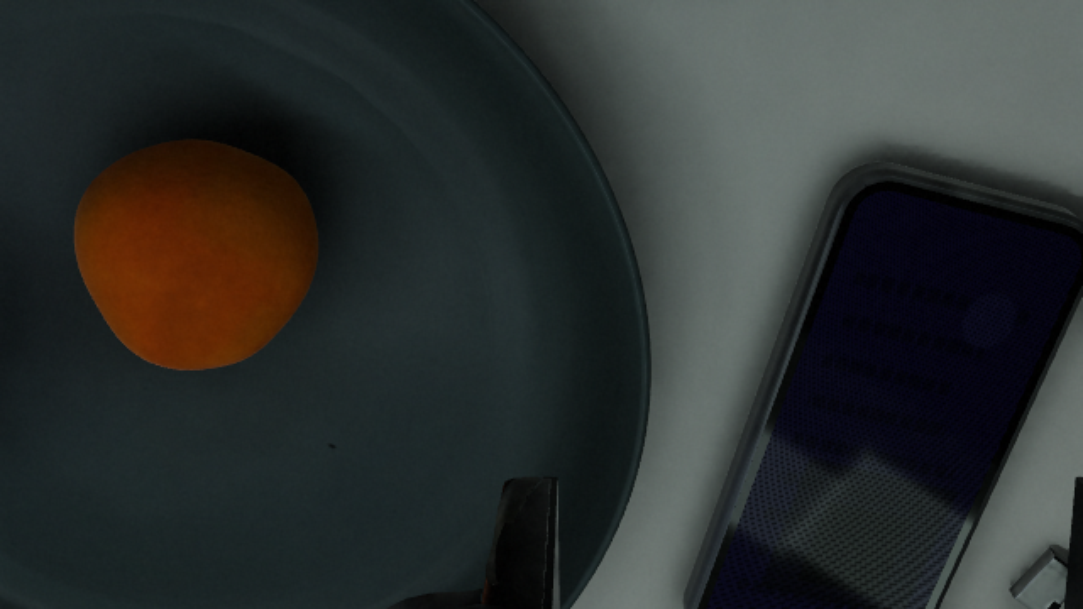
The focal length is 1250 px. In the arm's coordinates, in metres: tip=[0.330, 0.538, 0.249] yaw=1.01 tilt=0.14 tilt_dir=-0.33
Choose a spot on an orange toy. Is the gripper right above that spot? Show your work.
Orange toy: pixel (214, 276)
Where the gripper would land: (672, 170)
Offset right in the picture ≈ -0.107 m
Offset up in the picture ≈ -0.006 m
Picture right, in the arm's axes = (cos(yaw), sin(yaw)) = (cos(1.01), sin(1.01)) = (0.532, 0.847)
Picture up, in the arm's axes = (-sin(yaw), cos(yaw)) = (-0.847, 0.532)
Move = offset right * picture right + offset up * picture up = -0.107 * (0.532, 0.847) + (-0.006) * (-0.847, 0.532) = (-0.052, -0.094) m
New position = tip + move = (0.330, 0.538) + (-0.052, -0.094) = (0.278, 0.444) m
Distance to move = sqrt((-0.052)^2 + (-0.094)^2) = 0.107 m
Lined up (within 0.02 m)? 0.107 >= 0.02, so no
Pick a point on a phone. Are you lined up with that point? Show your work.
Phone: pixel (894, 510)
Where the gripper would land: (672, 170)
Offset right in the picture ≈ 0.063 m
Offset up in the picture ≈ -0.096 m
Picture right, in the arm's axes = (cos(yaw), sin(yaw)) = (cos(1.01), sin(1.01)) = (0.532, 0.847)
Picture up, in the arm's axes = (-sin(yaw), cos(yaw)) = (-0.847, 0.532)
Move = offset right * picture right + offset up * picture up = 0.063 * (0.532, 0.847) + (-0.096) * (-0.847, 0.532) = (0.115, 0.002) m
New position = tip + move = (0.330, 0.538) + (0.115, 0.002) = (0.445, 0.540) m
Distance to move = sqrt(0.115^2 + 0.002^2) = 0.115 m
Lined up (within 0.02 m)? 0.115 >= 0.02, so no
